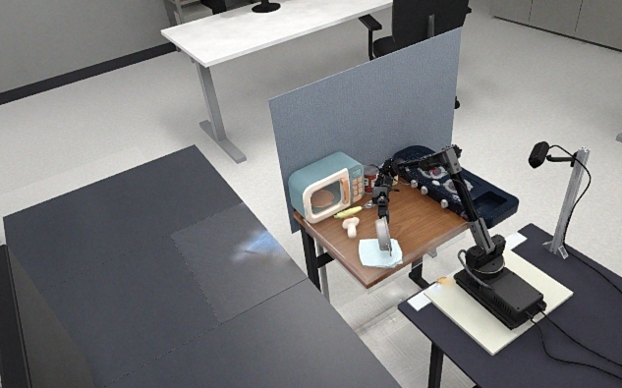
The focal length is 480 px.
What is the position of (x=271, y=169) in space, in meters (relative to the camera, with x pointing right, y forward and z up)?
(-0.249, 3.030, 0.156)

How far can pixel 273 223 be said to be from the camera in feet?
8.591

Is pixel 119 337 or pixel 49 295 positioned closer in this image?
pixel 119 337

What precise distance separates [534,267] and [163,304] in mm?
1013

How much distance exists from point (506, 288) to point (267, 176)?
6.481ft

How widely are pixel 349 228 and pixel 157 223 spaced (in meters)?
0.623

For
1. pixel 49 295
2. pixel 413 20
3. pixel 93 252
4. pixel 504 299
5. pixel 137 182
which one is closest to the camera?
pixel 504 299

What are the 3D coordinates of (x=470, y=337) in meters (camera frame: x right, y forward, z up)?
(0.391, 1.176, -0.352)

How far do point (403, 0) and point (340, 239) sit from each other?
1757mm

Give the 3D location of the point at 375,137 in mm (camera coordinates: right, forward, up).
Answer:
(226, 1670, 199)

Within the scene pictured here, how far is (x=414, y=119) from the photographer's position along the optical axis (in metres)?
1.736

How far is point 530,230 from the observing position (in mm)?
1440

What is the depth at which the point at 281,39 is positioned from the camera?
2799 millimetres

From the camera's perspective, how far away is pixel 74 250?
4.910 ft

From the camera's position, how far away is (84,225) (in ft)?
5.224

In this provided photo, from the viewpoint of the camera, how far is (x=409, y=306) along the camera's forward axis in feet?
4.153

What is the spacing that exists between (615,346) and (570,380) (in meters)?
0.156

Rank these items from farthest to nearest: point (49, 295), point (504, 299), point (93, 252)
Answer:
point (93, 252) > point (49, 295) > point (504, 299)

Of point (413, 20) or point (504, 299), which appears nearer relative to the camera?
point (504, 299)

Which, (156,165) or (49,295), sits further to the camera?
(156,165)

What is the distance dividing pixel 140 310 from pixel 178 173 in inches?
25.05

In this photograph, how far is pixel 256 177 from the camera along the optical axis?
2.979 meters

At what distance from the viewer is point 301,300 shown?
1.250 metres
